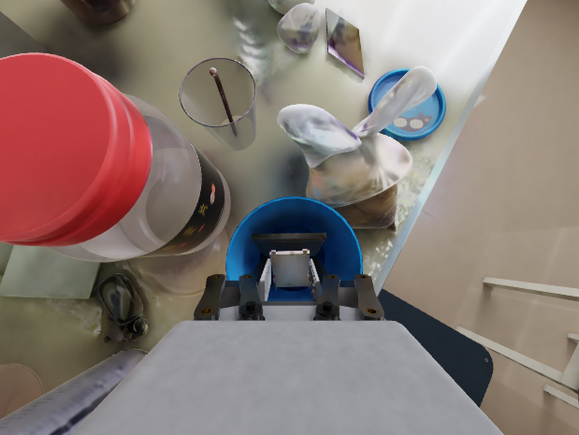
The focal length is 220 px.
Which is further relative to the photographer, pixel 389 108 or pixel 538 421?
pixel 538 421

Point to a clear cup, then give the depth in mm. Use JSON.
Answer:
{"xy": [207, 85], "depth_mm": 285}

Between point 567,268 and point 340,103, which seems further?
point 567,268

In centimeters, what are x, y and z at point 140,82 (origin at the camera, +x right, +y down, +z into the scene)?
(-23.9, -21.6, 35.9)

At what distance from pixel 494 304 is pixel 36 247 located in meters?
1.517

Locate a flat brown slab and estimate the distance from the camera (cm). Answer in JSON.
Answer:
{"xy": [347, 36], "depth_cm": 35.9}

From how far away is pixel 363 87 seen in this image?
1.152 ft

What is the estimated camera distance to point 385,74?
0.338 metres

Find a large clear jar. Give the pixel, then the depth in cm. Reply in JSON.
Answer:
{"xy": [178, 198], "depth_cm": 17.8}

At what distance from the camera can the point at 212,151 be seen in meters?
0.339

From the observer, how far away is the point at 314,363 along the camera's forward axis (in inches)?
2.53

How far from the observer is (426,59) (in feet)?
1.171

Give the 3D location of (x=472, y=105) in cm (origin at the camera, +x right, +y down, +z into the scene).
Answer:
(28.6, -17.5, 34.5)

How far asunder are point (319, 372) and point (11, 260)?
1.374 ft

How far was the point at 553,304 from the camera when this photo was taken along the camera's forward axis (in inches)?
40.20

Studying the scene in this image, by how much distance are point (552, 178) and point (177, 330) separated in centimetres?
172.7

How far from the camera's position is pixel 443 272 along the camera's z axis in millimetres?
1052

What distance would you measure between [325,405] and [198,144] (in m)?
0.360

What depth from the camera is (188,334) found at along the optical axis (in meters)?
0.078
